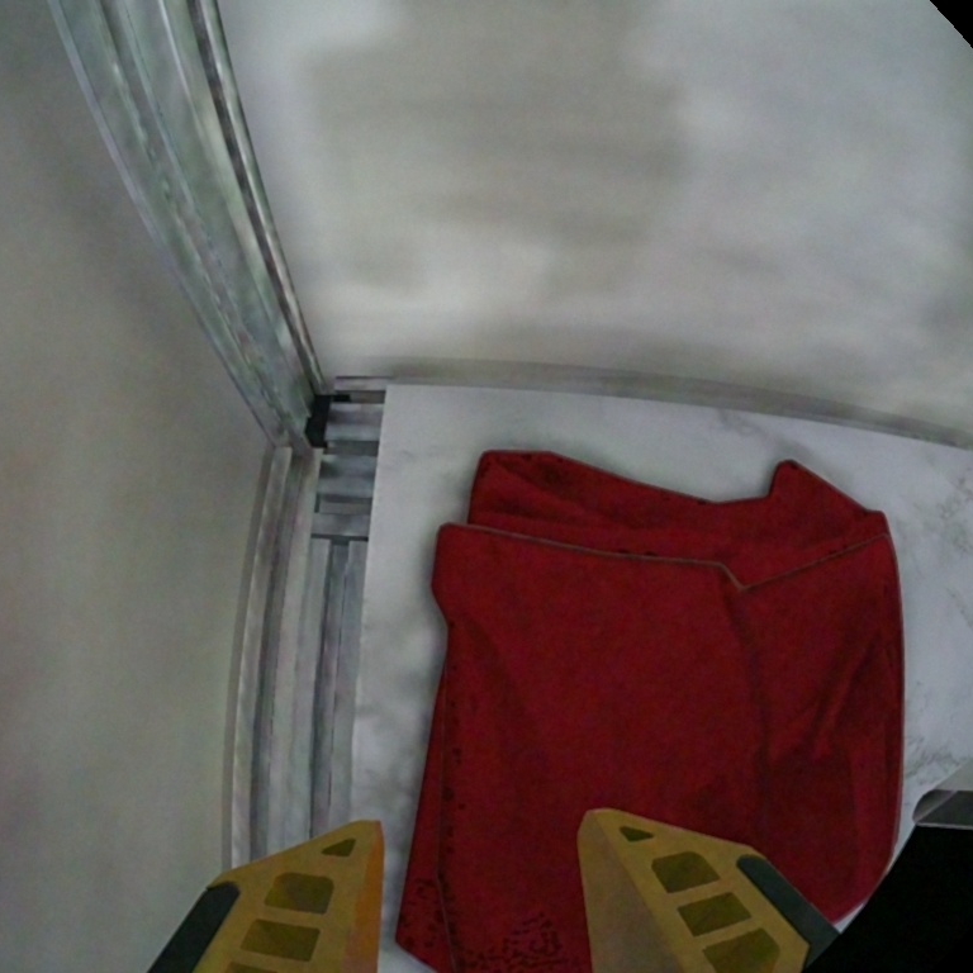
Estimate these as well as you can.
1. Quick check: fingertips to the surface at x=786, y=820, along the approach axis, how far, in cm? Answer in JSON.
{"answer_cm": 1.9}
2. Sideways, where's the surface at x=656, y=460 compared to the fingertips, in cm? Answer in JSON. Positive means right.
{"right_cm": 9.1}
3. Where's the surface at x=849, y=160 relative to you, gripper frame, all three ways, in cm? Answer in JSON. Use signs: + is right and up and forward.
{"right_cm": 13.5, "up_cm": 17.8, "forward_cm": 6.3}
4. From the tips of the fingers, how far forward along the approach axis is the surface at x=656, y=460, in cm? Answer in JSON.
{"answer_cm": 13.9}
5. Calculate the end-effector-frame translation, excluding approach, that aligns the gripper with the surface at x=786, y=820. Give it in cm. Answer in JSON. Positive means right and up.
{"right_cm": 14.1, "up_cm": -8.1}
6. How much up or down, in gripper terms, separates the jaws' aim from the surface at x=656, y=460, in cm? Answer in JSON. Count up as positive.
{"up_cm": 4.6}
